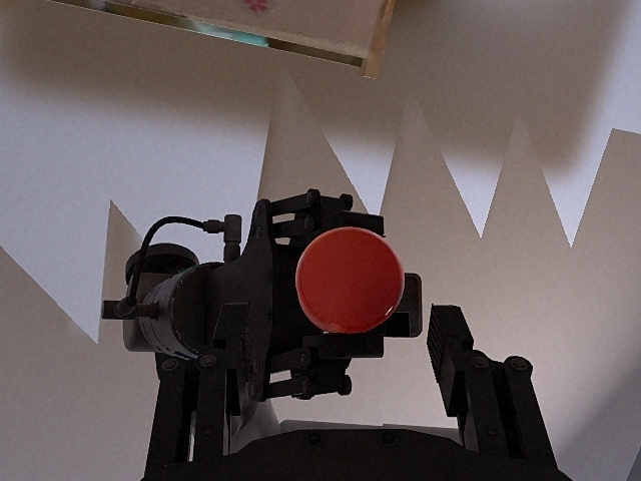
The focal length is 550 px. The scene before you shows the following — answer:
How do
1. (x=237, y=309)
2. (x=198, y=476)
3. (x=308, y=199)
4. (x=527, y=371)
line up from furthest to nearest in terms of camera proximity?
(x=308, y=199) → (x=237, y=309) → (x=527, y=371) → (x=198, y=476)

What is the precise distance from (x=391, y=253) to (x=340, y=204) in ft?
0.149

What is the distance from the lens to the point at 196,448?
4.83 inches

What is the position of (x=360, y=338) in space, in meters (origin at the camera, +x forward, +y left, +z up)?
(0.185, -0.013, -0.033)

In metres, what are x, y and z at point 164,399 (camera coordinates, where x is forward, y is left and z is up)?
(0.135, 0.039, -0.039)

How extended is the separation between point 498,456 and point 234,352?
0.233 ft

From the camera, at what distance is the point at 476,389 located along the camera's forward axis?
0.140 metres

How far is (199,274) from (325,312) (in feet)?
0.511

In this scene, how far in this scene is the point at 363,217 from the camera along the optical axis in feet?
0.636

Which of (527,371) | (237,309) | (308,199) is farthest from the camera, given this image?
(308,199)

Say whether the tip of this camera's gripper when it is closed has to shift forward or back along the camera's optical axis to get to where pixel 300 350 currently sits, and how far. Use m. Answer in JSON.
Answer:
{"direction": "forward", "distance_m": 0.033}

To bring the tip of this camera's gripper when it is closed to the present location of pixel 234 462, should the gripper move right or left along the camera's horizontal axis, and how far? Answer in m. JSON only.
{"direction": "left", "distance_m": 0.025}

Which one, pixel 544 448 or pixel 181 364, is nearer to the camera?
pixel 544 448

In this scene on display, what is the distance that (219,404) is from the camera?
0.438 ft

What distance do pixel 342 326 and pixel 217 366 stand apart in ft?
0.155

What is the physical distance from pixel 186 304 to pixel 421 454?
215mm

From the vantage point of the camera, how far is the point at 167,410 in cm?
13.2

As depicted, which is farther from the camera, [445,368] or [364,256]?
[364,256]

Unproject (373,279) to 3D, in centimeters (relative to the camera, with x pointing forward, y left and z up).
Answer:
(18.0, -1.7, -1.3)

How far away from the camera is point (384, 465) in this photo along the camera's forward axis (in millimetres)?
116

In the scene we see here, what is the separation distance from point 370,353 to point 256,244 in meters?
0.088

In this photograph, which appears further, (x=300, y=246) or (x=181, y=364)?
(x=300, y=246)

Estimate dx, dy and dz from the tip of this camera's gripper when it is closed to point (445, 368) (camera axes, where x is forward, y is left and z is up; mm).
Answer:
(-19, -29, -11)

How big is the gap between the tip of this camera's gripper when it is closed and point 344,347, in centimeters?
1.3

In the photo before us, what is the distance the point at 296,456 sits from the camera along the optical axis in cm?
11.8

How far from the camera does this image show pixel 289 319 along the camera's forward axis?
9.15 inches

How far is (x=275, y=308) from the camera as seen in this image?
22.9 cm
